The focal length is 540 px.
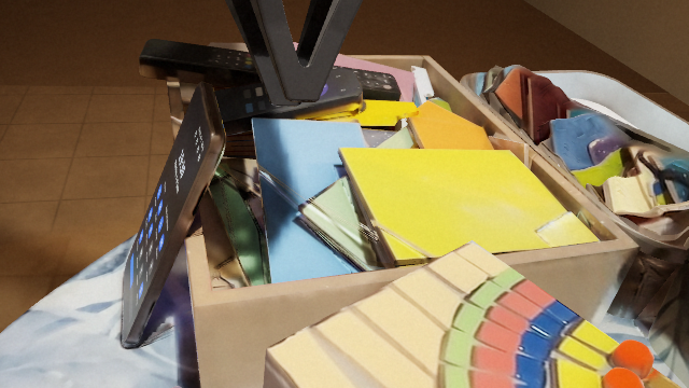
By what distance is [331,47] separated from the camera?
23.5 cm

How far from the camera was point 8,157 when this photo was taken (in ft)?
5.960

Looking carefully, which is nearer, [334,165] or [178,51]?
[334,165]

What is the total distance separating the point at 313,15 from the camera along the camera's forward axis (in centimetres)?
26.6

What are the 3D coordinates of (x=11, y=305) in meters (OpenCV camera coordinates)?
(-0.812, 0.271, 1.315)

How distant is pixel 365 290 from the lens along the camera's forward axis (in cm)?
29.8

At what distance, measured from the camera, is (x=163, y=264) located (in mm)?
311

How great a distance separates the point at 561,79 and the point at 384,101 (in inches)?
10.21

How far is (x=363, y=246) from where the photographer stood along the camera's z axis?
0.341m

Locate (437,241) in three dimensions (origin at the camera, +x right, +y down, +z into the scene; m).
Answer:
(0.057, 0.029, 0.332)

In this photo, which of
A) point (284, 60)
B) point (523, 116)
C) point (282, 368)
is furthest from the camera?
point (523, 116)

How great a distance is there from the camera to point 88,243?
4.994 feet

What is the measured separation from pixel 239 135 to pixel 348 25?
221mm

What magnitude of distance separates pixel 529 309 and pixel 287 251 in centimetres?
19.0

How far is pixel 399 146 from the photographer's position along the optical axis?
1.428 feet

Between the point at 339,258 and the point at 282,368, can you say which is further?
the point at 339,258

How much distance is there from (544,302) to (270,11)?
15.4 centimetres

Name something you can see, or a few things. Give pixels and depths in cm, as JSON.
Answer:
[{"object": "black smartphone", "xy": [201, 123], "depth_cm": 30.2}, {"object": "green tile shard", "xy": [231, 220], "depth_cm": 38.7}]
